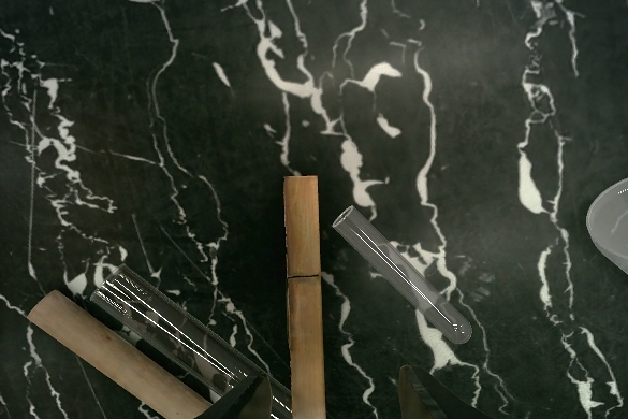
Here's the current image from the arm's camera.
quick check: pixel (x=611, y=99) left or right of the tool tip
right
Is the light wooden bar at (x=297, y=306) on the gripper's line, within 12 mm?
no
Does the brown wooden stick at (x=127, y=365) sit on the left-hand side of the gripper in this picture?
yes
The clear test tube at (x=386, y=260) is on the left or the right of the end effector?
right
Would the clear test tube at (x=386, y=260) remain out ahead of the end effector after it moves 90 mm forward?
no
Going 79 mm along the direction the fingers point: short of the brown wooden stick at (x=127, y=365) still?
no
